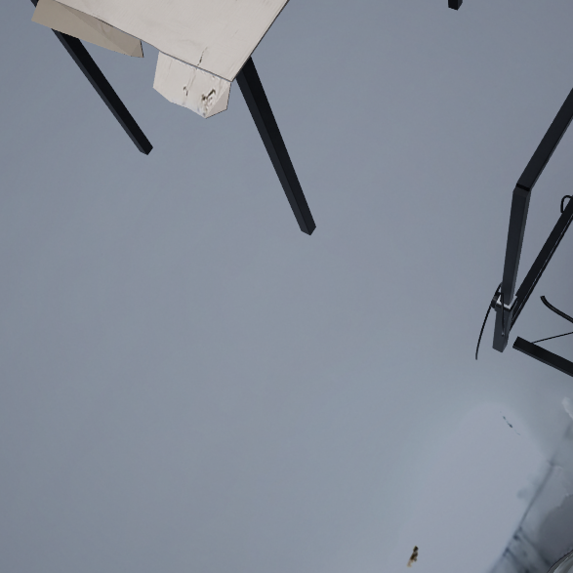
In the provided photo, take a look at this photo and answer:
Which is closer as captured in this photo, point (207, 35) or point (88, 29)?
point (207, 35)

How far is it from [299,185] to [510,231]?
712 mm

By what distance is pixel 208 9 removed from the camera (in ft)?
4.12

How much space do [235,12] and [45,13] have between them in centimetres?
37.8

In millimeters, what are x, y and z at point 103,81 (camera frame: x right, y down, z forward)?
(-449, -505, 1807)

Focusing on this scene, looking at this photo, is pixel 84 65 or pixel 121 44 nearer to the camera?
pixel 121 44

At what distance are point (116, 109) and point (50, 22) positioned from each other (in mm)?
543

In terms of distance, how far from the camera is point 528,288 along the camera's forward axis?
1.53m

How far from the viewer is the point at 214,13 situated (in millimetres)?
1248

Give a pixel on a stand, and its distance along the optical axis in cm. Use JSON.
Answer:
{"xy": [557, 128], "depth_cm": 95.4}

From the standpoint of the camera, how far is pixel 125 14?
1291 millimetres

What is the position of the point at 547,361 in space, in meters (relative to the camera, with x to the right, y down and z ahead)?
(0.581, 0.167, 1.612)

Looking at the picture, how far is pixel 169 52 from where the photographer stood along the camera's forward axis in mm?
1237

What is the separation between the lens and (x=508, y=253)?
1.13 metres

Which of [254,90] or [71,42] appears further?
[71,42]

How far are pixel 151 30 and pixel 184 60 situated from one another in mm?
97

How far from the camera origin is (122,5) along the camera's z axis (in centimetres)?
130.0

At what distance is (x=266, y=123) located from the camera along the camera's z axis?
4.687 ft
